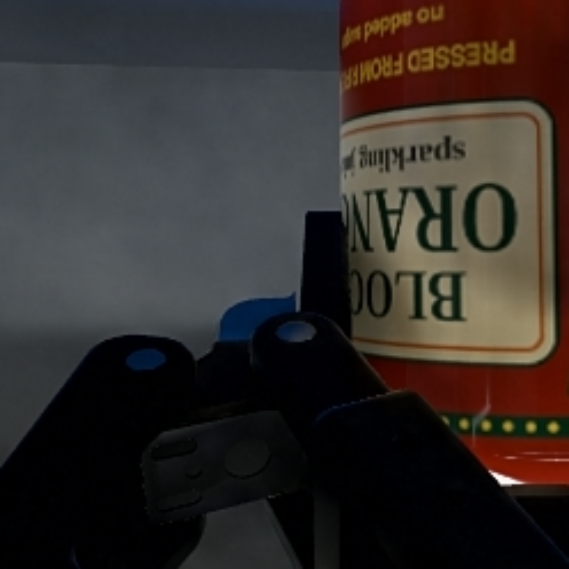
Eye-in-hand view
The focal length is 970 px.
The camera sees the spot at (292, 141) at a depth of 43 centimeters.
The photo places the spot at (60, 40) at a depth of 37 centimeters.
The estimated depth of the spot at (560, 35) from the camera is 13 centimeters.
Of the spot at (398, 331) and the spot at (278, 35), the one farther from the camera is the spot at (278, 35).
